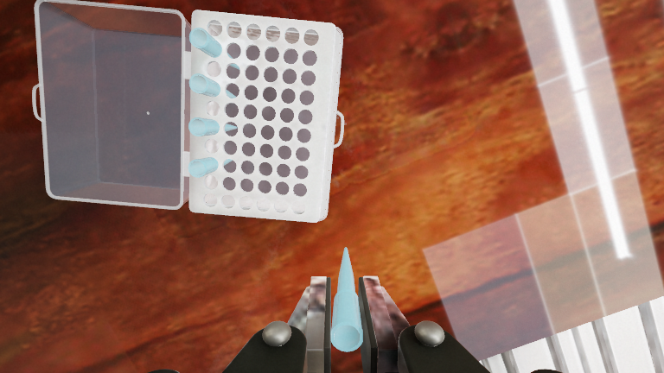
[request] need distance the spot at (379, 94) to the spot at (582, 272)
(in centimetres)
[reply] Approximately 22.0 centimetres.
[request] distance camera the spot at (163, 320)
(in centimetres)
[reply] Approximately 26.1 centimetres.
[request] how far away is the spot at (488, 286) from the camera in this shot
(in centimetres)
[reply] Approximately 25.8 centimetres.
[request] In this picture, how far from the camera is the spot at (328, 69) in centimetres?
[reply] Approximately 17.3 centimetres.
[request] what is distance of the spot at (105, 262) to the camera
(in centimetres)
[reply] Approximately 25.2 centimetres.
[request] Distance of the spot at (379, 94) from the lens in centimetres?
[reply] Approximately 23.1 centimetres.
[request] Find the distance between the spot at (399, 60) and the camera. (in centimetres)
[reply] Approximately 22.7 centimetres.
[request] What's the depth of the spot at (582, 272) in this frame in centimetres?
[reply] Approximately 25.6 centimetres.
